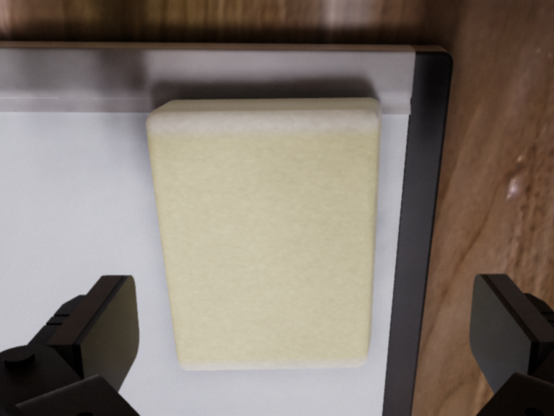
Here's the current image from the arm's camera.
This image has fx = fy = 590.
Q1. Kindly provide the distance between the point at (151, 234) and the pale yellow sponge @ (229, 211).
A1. approximately 4.0 cm

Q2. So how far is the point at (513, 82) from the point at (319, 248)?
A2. approximately 9.0 cm

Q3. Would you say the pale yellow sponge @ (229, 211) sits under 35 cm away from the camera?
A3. yes

